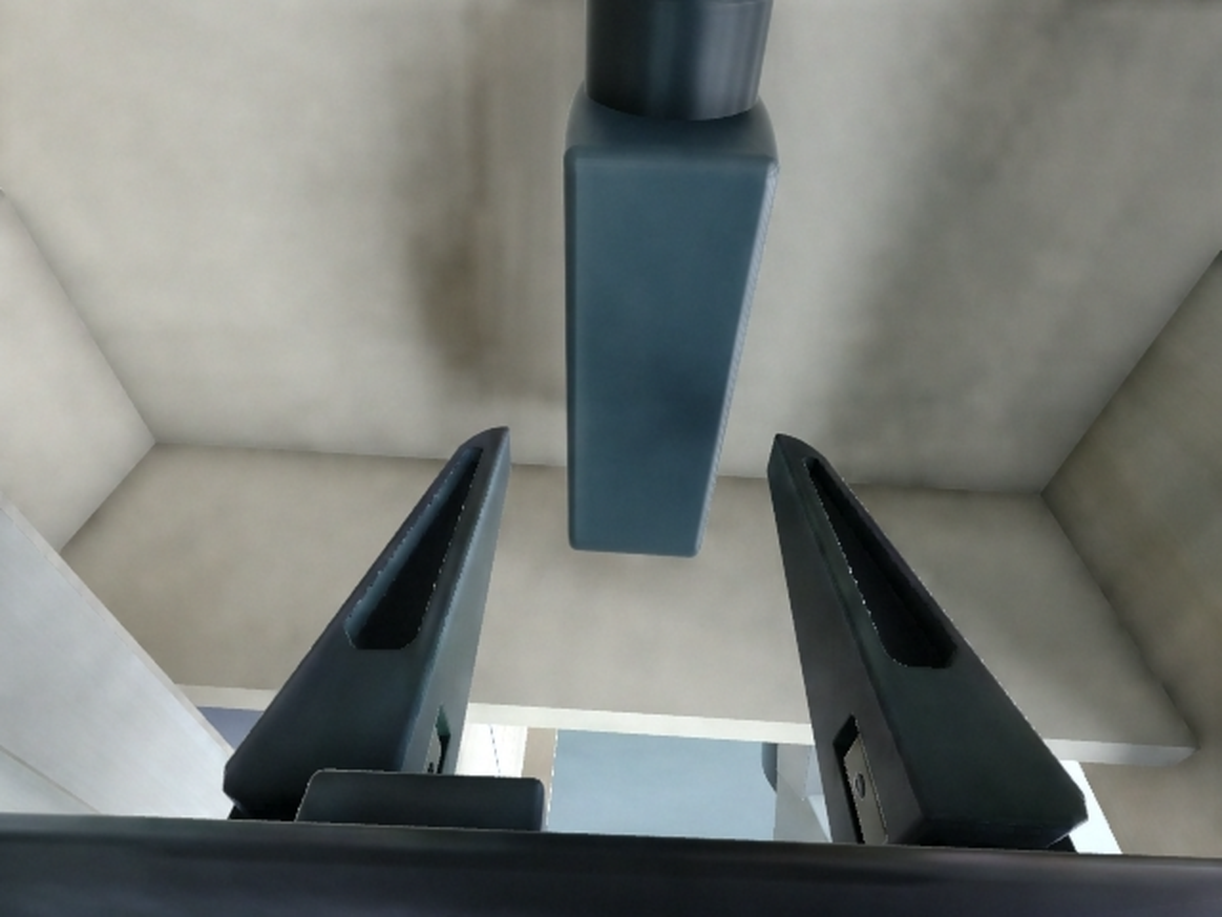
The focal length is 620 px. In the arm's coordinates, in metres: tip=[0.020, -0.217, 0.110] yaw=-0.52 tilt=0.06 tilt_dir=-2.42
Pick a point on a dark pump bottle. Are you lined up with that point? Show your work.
Dark pump bottle: at (638, 306)
Spot straight below the gripper: (645, 415)
Offset right in the picture ≈ -0.002 m
Offset up in the picture ≈ 0.024 m
Picture right, in the arm's axes = (cos(yaw), sin(yaw)) = (cos(-0.52), sin(-0.52)) = (0.868, -0.497)
Picture up, in the arm's axes = (-sin(yaw), cos(yaw)) = (0.497, 0.868)
Move = offset right · picture right + offset up · picture up = -0.002 · (0.868, -0.497) + 0.024 · (0.497, 0.868) = (0.010, 0.022) m
Target = tip + move = (0.020, -0.217) + (0.010, 0.022) = (0.030, -0.195) m
Distance to move = √(0.010² + 0.022²) = 0.024 m
Lined up (within 0.02 m)? 0.024 ≥ 0.02, so no
